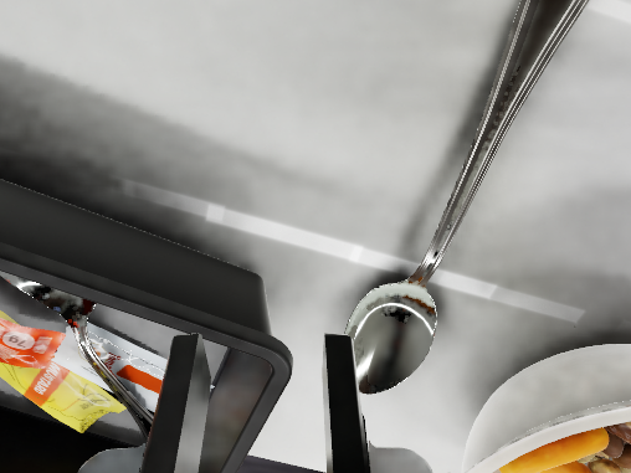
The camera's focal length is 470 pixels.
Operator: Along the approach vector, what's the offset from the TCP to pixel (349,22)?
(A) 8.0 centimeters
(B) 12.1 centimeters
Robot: (A)
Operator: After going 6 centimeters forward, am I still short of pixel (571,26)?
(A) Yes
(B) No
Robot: (A)
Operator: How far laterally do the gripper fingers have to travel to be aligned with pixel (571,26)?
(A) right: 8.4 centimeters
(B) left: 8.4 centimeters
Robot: (A)
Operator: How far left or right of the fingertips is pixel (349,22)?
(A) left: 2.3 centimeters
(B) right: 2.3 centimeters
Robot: (B)
